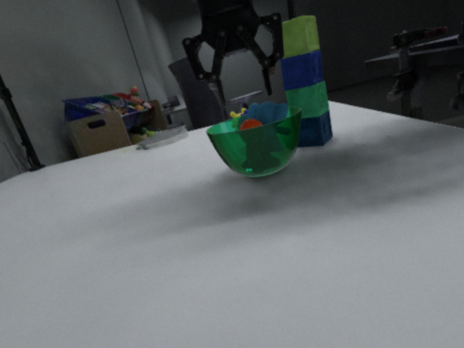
Q: Can you estimate how wide the blue cube at (303,64) actually is?
1) 4.1 inches
2) 8.4 inches
3) 17.1 inches
4) 2.0 inches
A: 4
Q: what's the real distance the green bowl at (249,145) to the blue cube at (303,64)
1) 7.7 inches
2) 5.2 inches
3) 3.5 inches
A: 1
Q: how long is the blue cube at (303,64) actually, not in the image
1) 2.8 inches
2) 4.4 inches
A: 1
